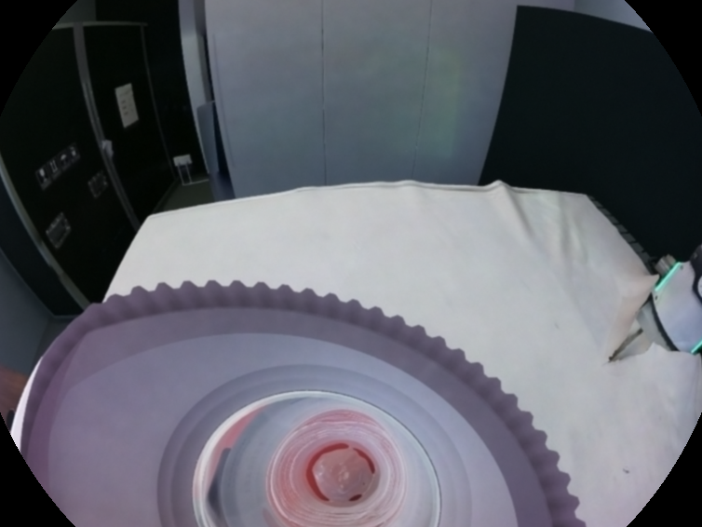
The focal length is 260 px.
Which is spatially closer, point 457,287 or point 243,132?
point 457,287

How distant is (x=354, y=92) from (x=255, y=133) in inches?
15.88

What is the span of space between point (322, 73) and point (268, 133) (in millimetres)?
307

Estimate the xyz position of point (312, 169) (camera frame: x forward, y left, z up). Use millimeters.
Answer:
(1036, 161, 389)

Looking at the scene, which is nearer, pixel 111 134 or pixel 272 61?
pixel 272 61

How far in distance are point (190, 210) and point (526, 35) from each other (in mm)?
1285

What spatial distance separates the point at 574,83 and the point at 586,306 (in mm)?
835

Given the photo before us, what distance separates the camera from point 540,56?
583mm

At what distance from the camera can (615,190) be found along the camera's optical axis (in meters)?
0.497

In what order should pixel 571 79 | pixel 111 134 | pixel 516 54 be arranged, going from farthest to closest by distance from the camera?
pixel 111 134
pixel 516 54
pixel 571 79

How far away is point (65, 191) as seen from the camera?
27.78 inches

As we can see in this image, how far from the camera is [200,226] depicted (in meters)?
0.387

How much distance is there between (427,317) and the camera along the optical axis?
0.910 feet

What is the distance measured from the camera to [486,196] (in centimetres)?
47.5

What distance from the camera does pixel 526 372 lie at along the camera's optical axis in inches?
8.78

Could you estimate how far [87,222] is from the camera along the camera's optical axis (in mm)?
902

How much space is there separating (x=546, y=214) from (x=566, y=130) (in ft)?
1.766

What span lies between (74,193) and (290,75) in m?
1.250

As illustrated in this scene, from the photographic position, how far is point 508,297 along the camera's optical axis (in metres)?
0.298

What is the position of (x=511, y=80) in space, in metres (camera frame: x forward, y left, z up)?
(0.768, -0.675, 0.770)

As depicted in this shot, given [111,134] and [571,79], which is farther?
[111,134]

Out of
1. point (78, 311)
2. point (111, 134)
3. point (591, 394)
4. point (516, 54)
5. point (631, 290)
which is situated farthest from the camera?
point (111, 134)

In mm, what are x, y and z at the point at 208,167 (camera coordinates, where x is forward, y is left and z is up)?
(960, 613, 414)
